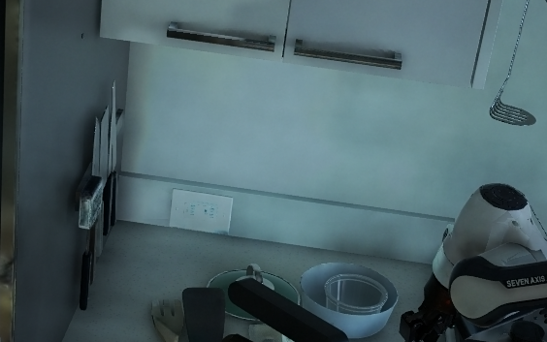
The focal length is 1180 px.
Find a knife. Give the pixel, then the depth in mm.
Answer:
(83, 304), 2025 mm

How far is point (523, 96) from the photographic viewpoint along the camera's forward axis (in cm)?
222.4

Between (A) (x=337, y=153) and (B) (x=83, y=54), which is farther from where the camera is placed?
(A) (x=337, y=153)

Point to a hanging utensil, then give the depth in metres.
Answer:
[532,120], 2.051 metres

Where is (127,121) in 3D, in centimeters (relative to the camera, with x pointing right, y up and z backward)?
(-28.6, 9.7, -230.4)

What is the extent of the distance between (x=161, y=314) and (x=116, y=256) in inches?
8.22

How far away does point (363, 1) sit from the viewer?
1.830 metres

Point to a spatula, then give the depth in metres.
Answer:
[206, 300], 2.055 metres

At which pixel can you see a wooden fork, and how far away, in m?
[171, 335], 2.021 m

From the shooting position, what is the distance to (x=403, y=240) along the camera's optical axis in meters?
2.354

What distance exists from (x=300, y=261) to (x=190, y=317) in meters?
0.356

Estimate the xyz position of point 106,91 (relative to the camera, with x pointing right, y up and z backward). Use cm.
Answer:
(-29.2, 13.9, -205.0)

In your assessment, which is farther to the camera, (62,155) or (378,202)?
(378,202)

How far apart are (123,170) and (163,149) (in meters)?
0.095

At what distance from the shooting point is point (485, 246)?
1.720 m

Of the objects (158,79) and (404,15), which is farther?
(158,79)

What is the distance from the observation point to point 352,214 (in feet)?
7.664

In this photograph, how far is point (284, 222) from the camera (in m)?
2.354

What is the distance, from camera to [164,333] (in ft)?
6.639

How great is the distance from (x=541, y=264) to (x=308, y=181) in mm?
829

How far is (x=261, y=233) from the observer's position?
93.24 inches
